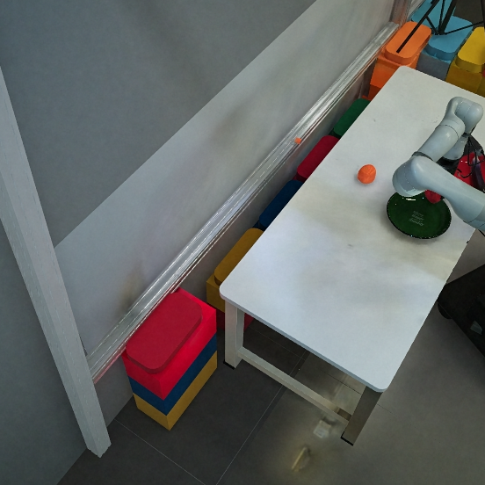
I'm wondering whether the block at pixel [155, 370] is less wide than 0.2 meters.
No

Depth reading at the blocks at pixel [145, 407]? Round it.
Around 2.2 meters

